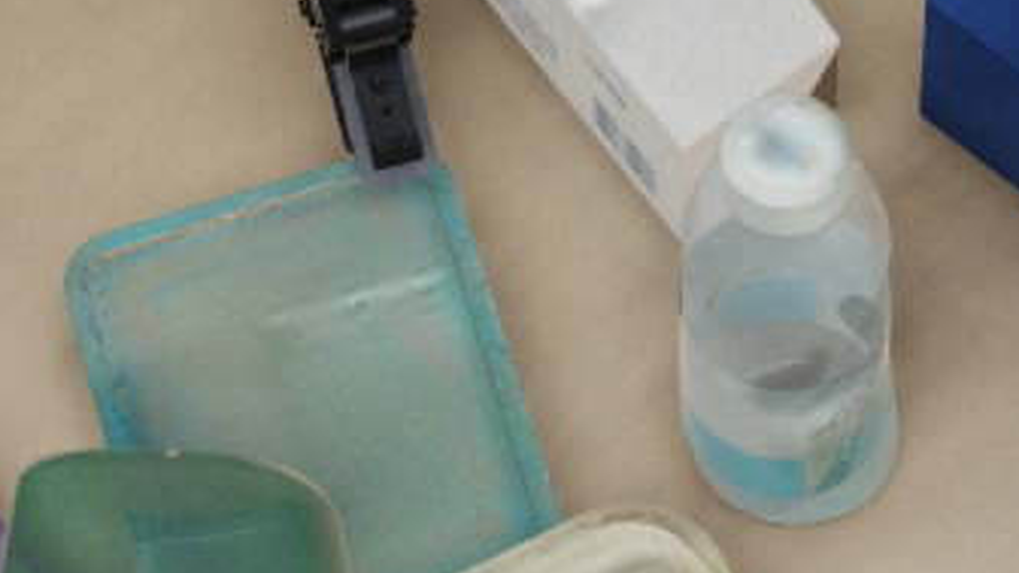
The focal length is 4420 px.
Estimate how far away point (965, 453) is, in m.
1.233
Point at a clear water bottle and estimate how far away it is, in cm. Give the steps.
Position in the image: (771, 401)
Edge pixels: (680, 339), (887, 339)
Span in pixels = 887 - 680 = 207 px
Actual span ~ 5.4 cm
Distance from the camera = focal length * actual span / span in pixels = 4420 * 5.4 / 207 = 115.3 cm
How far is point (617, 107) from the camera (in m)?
1.250
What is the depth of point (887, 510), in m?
1.225
